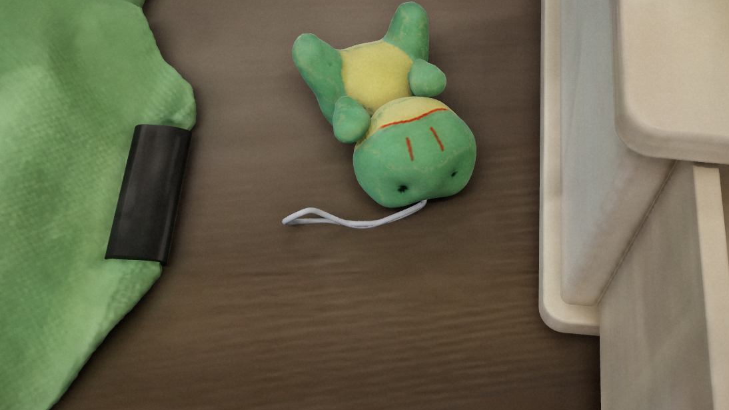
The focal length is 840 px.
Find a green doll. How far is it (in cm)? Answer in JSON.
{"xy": [372, 100], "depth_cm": 27.4}
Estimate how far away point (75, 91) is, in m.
0.28
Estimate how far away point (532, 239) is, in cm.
27.9
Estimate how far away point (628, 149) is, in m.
0.19
